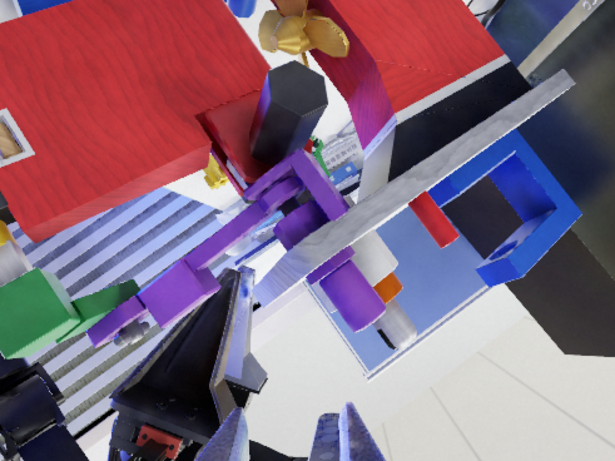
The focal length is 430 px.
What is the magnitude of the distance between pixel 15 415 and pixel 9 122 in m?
0.467

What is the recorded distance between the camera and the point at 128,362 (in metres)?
1.075

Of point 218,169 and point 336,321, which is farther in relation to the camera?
point 336,321

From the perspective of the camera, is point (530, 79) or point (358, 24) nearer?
point (358, 24)

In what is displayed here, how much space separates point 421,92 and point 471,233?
0.799 meters

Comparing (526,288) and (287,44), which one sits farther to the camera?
(526,288)

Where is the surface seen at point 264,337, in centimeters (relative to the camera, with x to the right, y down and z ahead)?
(-11.3, 28.7, 119.7)

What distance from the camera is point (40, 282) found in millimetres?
144

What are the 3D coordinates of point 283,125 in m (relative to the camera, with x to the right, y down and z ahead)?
(-0.008, -0.035, 0.146)

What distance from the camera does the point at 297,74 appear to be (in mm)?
143

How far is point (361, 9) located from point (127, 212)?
100.9 centimetres

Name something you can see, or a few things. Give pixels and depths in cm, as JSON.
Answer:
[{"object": "red rectangular block", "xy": [129, 128], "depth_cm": 16.6}, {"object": "link", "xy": [187, 276], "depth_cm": 16.1}, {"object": "purple-headed cylinder", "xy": [346, 286], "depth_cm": 14.6}, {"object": "green block", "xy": [14, 323], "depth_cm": 14.0}, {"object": "red upright block", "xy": [447, 89], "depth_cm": 21.1}]

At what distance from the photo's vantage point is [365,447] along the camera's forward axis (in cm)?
8.5

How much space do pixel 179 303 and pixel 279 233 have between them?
4.6 centimetres

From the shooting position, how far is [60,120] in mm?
162

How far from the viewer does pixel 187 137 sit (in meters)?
0.170

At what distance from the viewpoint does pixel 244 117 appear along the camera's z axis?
0.588 feet

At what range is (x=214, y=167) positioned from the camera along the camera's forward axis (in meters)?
0.514
